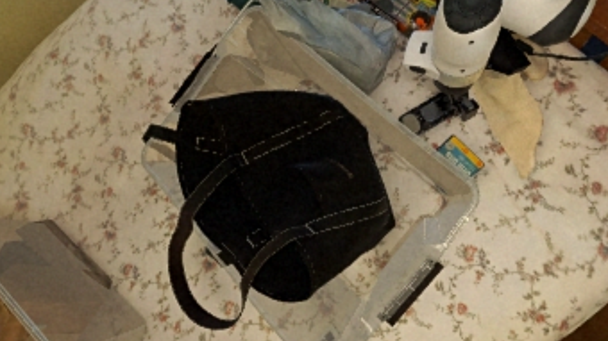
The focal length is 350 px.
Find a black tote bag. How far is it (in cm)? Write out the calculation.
Position in the image: (261, 215)
Edges: (233, 94), (298, 301)
Size in the image = sqrt((298 - 233)^2 + (301 - 94)^2) = 217 px
Real size: about 37.7 cm
Distance = focal length * real size / size in the image = 350 * 37.7 / 217 = 60.8 cm
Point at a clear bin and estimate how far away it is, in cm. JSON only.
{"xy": [70, 334], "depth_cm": 73.3}
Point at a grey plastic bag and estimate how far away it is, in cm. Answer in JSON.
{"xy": [358, 40], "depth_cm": 70.4}
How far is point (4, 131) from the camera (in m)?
1.066
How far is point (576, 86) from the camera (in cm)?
72.6
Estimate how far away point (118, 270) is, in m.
0.960
